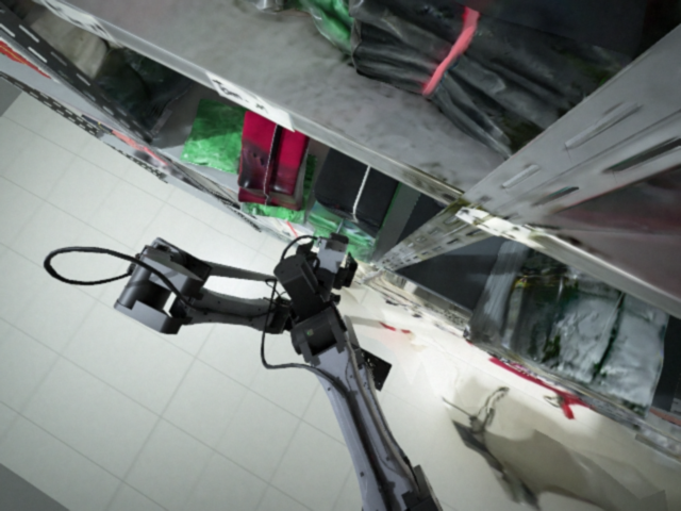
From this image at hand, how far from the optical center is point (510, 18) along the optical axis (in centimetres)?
14.2

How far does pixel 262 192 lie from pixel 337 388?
55.2cm

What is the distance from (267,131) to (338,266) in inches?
18.02

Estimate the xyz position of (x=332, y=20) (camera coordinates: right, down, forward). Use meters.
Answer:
(-0.008, -0.232, 0.221)

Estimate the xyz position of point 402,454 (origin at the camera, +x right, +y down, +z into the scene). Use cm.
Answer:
(9.2, 29.4, 33.0)

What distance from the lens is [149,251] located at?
52.7 centimetres

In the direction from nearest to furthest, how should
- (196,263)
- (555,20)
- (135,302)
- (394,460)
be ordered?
(555,20) < (394,460) < (135,302) < (196,263)

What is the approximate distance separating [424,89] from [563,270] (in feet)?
1.75

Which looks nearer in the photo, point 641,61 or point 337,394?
point 641,61

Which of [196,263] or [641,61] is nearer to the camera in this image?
[641,61]

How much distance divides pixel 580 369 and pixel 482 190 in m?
0.53

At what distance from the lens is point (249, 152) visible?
62.3cm

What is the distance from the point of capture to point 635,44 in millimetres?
131

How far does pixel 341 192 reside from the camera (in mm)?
517

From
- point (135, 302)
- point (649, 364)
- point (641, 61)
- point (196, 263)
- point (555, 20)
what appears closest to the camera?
point (641, 61)

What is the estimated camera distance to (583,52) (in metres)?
0.13

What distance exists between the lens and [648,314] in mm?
469

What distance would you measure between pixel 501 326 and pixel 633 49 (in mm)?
587

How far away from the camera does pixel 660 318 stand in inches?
18.53

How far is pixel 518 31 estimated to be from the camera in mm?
142

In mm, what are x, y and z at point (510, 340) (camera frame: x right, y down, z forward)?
(410, 204, 539)

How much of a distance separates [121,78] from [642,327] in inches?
55.63

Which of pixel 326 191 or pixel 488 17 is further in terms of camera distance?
pixel 326 191
